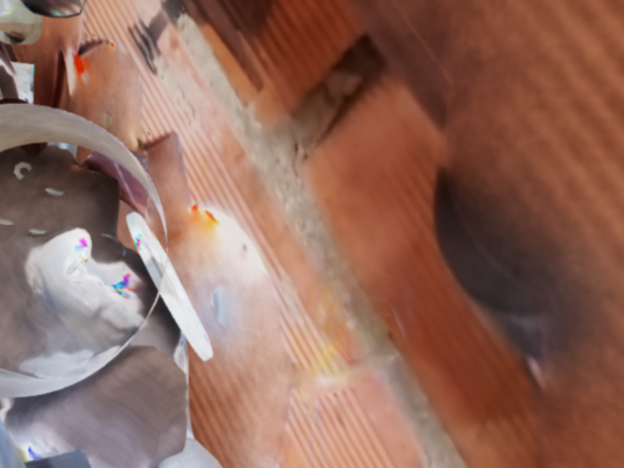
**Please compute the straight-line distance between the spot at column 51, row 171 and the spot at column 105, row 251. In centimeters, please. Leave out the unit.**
4.4

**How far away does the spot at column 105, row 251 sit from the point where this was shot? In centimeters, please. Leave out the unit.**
26.9

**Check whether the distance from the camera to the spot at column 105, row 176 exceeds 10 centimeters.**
yes

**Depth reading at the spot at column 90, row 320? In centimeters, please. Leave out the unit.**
25.1

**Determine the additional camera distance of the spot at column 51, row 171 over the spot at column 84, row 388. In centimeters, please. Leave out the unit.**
5.1

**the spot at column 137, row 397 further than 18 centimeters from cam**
yes

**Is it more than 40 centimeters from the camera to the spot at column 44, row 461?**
no

